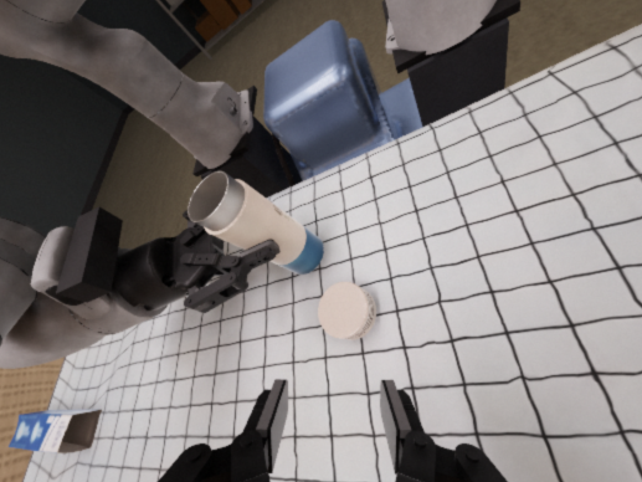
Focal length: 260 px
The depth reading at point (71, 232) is two hundred sixty-nine millimetres.
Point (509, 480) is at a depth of one hundred eighty-four millimetres.
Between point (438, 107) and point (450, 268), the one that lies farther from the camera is point (438, 107).
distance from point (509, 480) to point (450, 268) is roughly one hundred seventy-five millimetres
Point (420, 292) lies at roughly two hundred seventy-three millimetres from the camera.
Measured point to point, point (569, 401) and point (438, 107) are four hundred sixty-three millimetres apart.
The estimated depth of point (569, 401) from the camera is one hundred eighty-three millimetres.
